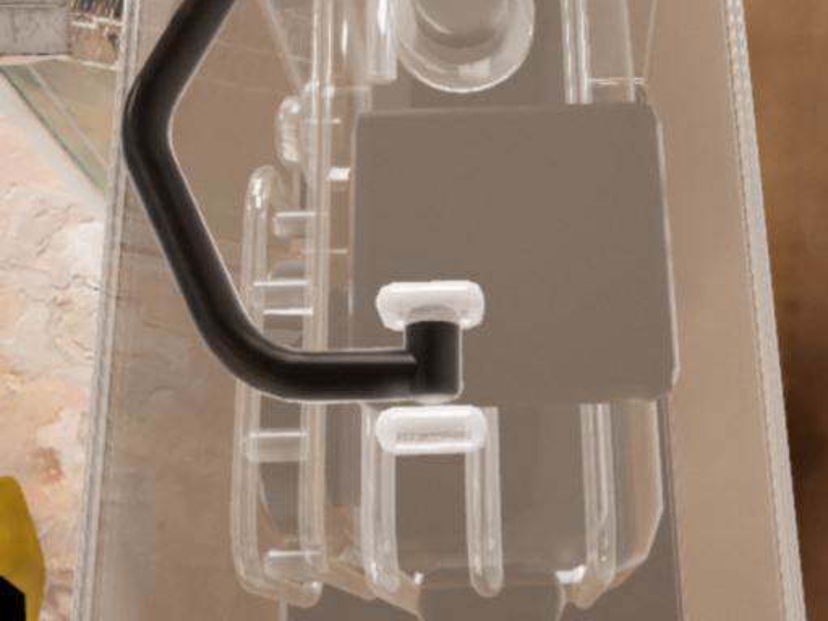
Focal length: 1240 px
Which direction and how far sideways to align the fingertips with the spot at [183, 33]? Answer: 3.0cm left
What distance along the pointing axis separates the jaws from the spot at [183, 33]? Answer: approx. 1.9cm
